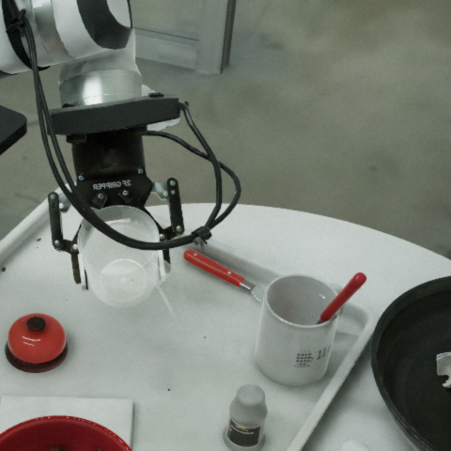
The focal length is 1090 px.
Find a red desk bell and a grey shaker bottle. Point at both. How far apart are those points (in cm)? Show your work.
Red desk bell: at (30, 353), depth ≈ 119.5 cm
Grey shaker bottle: at (247, 426), depth ≈ 111.0 cm
Difference in the image plane ≈ 23.7 cm
Depth difference = 119.5 - 111.0 = 8.5 cm
Straight-line distance = √(difference in the image plane² + depth difference²) = √(23.7² + 8.5²) = 25.2 cm
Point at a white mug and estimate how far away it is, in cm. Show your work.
Pixel: (278, 358)
Edges: (280, 385), (310, 275)
Apparent span = √((310 - 280)² + (385 - 275)²) = 114 px
Actual span ≈ 12.6 cm
Depth = focal length · actual span / apparent span = 1090 · 12.6 / 114 = 120.5 cm
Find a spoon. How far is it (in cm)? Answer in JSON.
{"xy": [336, 303], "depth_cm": 112.7}
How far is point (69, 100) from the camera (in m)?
1.125
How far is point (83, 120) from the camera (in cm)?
105.1
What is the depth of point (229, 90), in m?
2.972
